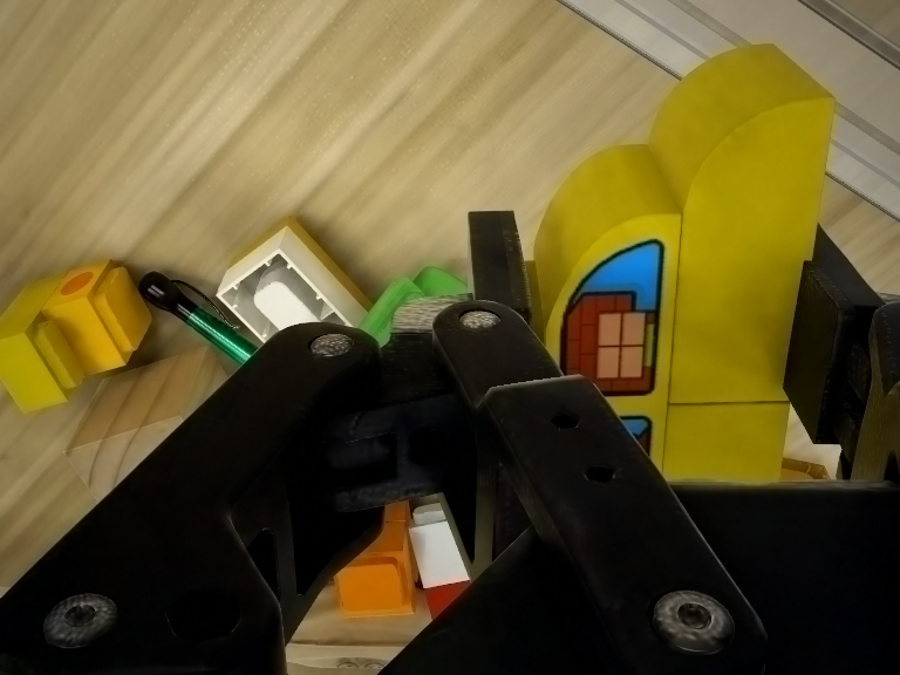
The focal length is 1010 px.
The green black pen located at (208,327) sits 397 mm from the camera.
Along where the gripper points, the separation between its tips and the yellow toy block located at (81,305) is 177 mm.
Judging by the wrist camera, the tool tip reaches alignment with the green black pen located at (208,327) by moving down.
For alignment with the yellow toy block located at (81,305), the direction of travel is left.
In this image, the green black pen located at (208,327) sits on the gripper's left.
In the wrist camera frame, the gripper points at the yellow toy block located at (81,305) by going down.
